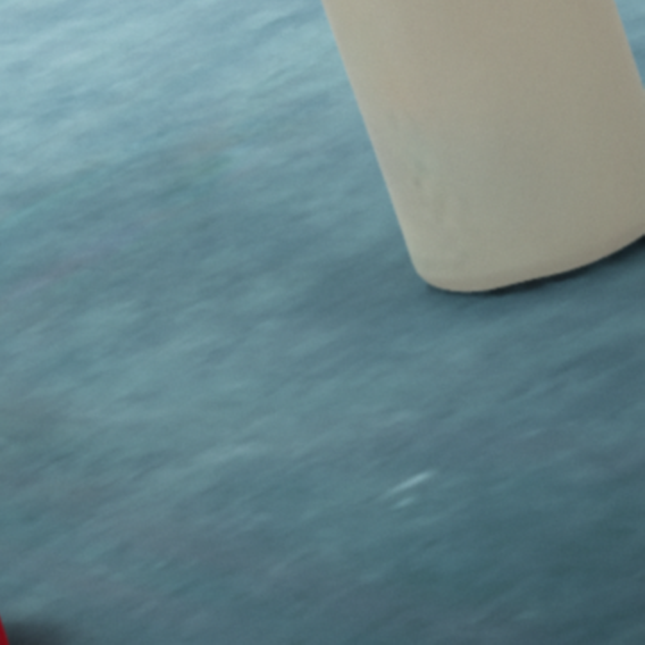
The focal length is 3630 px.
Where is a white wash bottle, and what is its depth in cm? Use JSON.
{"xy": [497, 90], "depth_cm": 66.8}
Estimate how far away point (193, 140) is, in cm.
86.5
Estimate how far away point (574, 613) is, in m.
0.536
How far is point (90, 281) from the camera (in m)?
0.786
